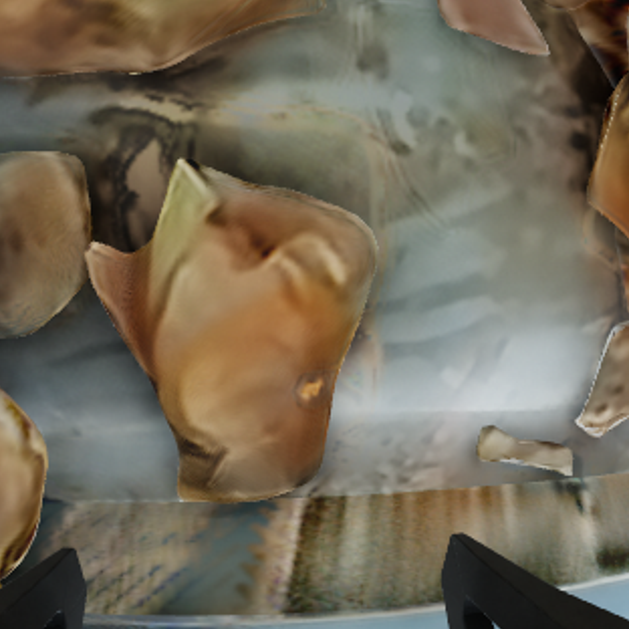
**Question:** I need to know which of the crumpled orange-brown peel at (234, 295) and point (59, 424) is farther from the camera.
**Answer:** point (59, 424)

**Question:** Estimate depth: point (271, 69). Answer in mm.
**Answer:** 156 millimeters

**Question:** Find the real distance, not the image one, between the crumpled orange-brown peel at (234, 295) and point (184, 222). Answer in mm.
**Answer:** 25 millimeters

